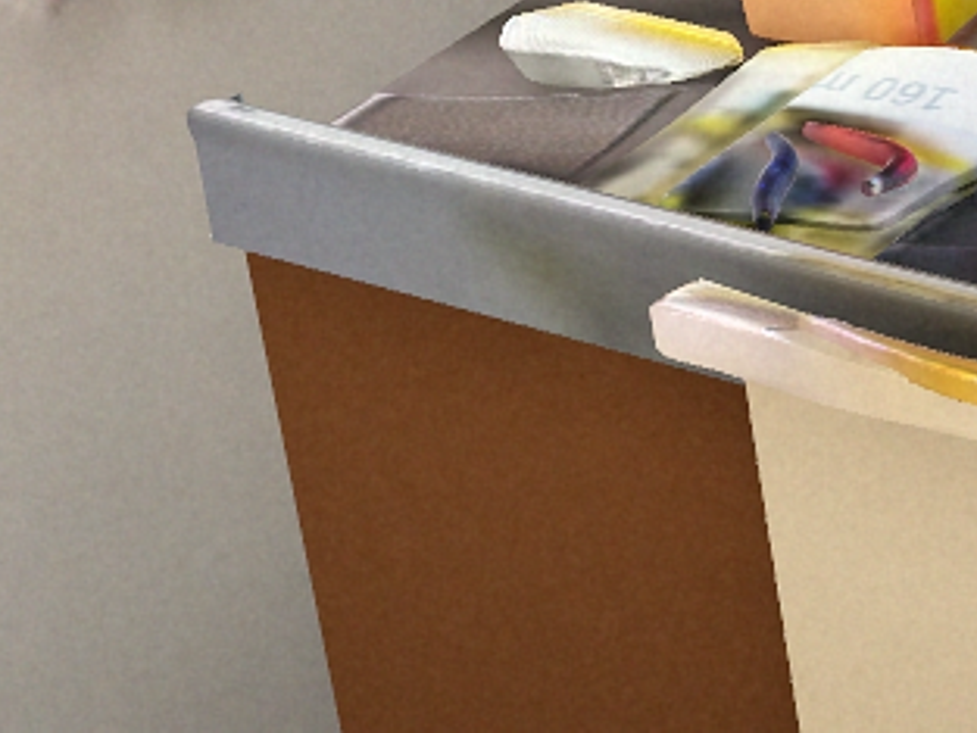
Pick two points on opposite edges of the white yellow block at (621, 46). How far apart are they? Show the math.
True size ≈ 11.3 cm
Opposite edges: (502, 46), (738, 46)
Apparent size = 738 - 502 = 236 px
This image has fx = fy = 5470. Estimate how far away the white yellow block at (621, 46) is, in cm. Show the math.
Distance from the camera = focal length × true size / apparent size = 5470 × 11.3 / 236 = 261.9 cm
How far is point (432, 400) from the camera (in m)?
2.557
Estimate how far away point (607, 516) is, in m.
2.514
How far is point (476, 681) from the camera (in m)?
2.627
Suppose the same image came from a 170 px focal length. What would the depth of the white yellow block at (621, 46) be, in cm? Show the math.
Distance from the camera = focal length × true size / apparent size = 170 × 11.3 / 236 = 8.1 cm
